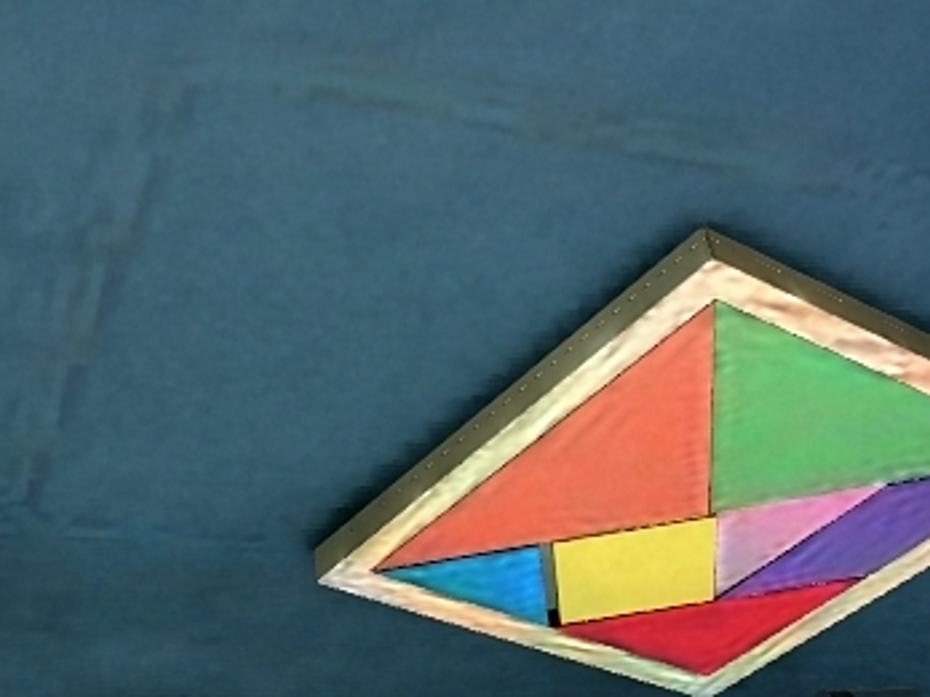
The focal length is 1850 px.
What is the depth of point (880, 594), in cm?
42.3
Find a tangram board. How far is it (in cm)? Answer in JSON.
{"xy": [482, 447], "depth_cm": 36.5}
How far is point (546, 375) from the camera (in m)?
0.35
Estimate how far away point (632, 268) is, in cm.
33.8
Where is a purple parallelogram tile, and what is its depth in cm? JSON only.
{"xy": [827, 556], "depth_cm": 40.7}
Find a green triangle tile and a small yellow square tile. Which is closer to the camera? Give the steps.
Green triangle tile: at (797, 423), depth ≈ 36.6 cm
Small yellow square tile: at (645, 564), depth ≈ 40.5 cm
Depths: 36.6 < 40.5
Closer to the camera: green triangle tile
